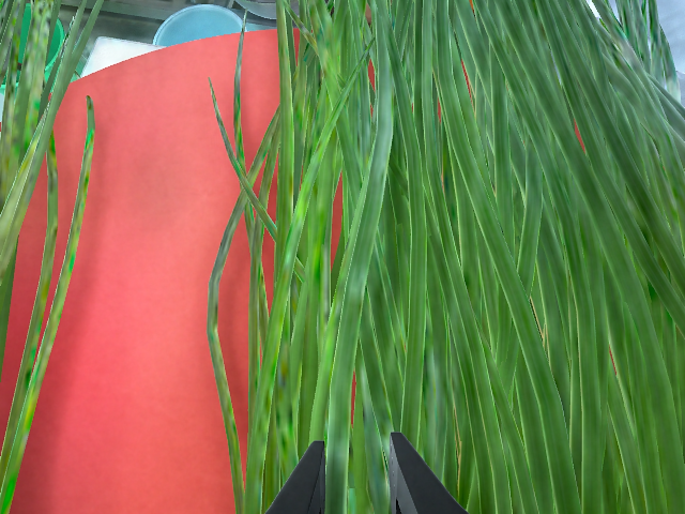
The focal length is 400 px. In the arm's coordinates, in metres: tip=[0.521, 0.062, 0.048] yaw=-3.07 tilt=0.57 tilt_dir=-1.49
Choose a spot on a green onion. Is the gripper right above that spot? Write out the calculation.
Green onion: pixel (389, 53)
Spot straight below the gripper: (356, 441)
Gap right in the image ≈ 0.014 m
Gap up in the image ≈ 0.133 m
Image right, in the arm's axes = (cos(yaw), sin(yaw)) = (cos(-3.07), sin(-3.07)) = (-0.997, -0.072)
Image up, in the arm's axes = (-sin(yaw), cos(yaw)) = (0.072, -0.997)
Move = gap right · image right + gap up · image up = 0.014 · (-0.997, -0.072) + 0.133 · (0.072, -0.997) = (-0.004, -0.134) m
Goal = tip + move = (0.521, 0.062) + (-0.004, -0.134) = (0.517, -0.072) m
Distance to move = √((-0.004)² + (-0.134)²) = 0.134 m
Lined up (within 0.02 m)? 0.134 ≥ 0.02, so no
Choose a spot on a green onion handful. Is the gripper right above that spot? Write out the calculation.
Green onion handful: pixel (323, 70)
Spot straight below the gripper: (356, 441)
Gap right in the image ≈ -0.011 m
Gap up in the image ≈ 0.136 m
Image right, in the arm's axes = (cos(yaw), sin(yaw)) = (cos(-3.07), sin(-3.07)) = (-0.997, -0.072)
Image up, in the arm's axes = (-sin(yaw), cos(yaw)) = (0.072, -0.997)
Move = gap right · image right + gap up · image up = -0.011 · (-0.997, -0.072) + 0.136 · (0.072, -0.997) = (0.021, -0.135) m
Goal = tip + move = (0.521, 0.062) + (0.021, -0.135) = (0.542, -0.073) m
Distance to move = √(0.021² + (-0.135)²) = 0.137 m
Lined up (within 0.02 m)? 0.137 ≥ 0.02, so no
